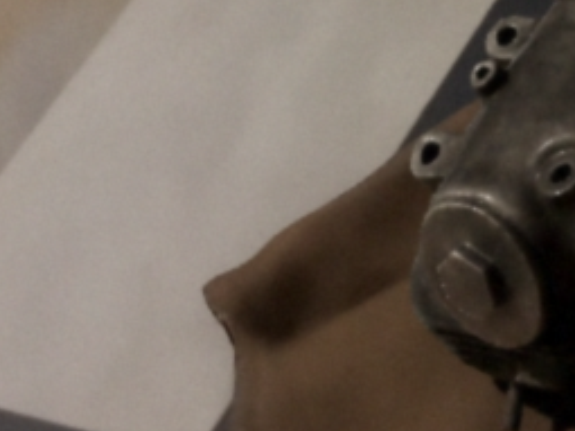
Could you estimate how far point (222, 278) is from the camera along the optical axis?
97.2 centimetres

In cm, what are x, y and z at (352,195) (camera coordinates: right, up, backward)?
(3.0, 0.9, -94.9)

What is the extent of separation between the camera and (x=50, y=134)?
1.21 m

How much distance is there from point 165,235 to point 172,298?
5.3 centimetres

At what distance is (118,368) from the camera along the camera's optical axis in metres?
1.01

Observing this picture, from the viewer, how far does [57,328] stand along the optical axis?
1065 millimetres

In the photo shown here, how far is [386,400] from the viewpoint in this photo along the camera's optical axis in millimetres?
866

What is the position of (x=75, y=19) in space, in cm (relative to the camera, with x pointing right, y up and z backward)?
(-13.2, 12.2, -129.4)

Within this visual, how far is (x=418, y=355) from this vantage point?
86.9 cm

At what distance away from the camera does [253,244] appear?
101.2cm

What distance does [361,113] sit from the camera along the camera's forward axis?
1034 mm

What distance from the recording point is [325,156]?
1.03 metres

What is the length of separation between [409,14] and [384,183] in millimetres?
156

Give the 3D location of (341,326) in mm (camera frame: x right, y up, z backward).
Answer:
(24, -48, -907)
